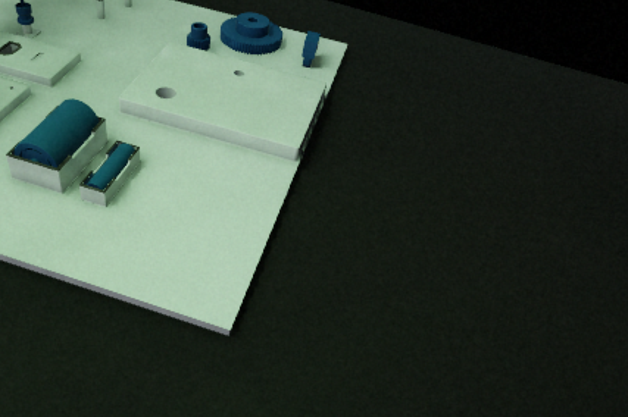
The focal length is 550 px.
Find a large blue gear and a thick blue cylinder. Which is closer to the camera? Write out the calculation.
Large blue gear: pixel (250, 28), depth: about 52.7 cm
Thick blue cylinder: pixel (69, 118), depth: about 37.8 cm
Compare the depths: 37.8 < 52.7
Closer to the camera: thick blue cylinder
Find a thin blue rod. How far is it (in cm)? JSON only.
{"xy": [122, 154], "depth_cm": 38.5}
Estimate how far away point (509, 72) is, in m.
0.579
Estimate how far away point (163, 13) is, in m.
0.570
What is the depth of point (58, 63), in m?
0.466
